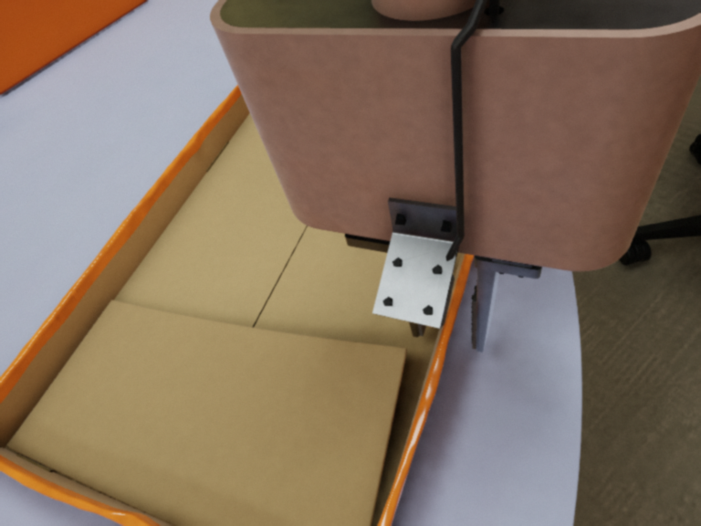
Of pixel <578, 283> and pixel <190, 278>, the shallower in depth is pixel <190, 278>.
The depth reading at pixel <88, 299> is 36.8 centimetres.
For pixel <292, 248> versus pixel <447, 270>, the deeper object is pixel <292, 248>.
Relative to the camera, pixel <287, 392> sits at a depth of 29.7 centimetres.
